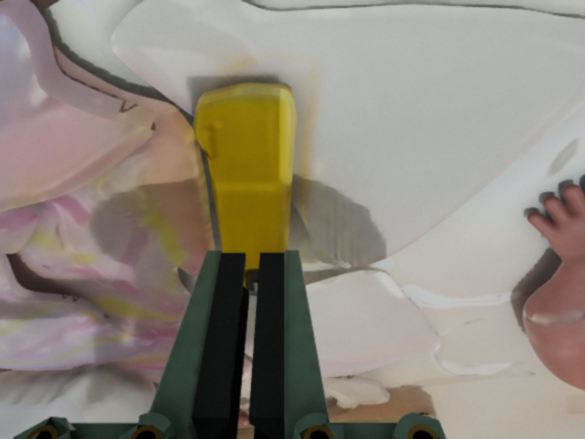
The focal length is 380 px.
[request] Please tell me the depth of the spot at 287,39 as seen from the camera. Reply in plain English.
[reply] The camera is 0.115 m from the spot at 287,39.
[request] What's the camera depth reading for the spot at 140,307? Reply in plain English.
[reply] That's 0.189 m.
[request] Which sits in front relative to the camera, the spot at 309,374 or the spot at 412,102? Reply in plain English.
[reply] That's the spot at 309,374.
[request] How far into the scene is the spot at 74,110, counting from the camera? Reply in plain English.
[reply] Roughly 0.115 m.
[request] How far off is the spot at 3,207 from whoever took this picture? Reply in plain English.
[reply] That's 0.119 m.
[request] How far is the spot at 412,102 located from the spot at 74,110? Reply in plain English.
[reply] Close to 0.103 m.
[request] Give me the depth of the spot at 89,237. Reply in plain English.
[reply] Looks like 0.153 m.
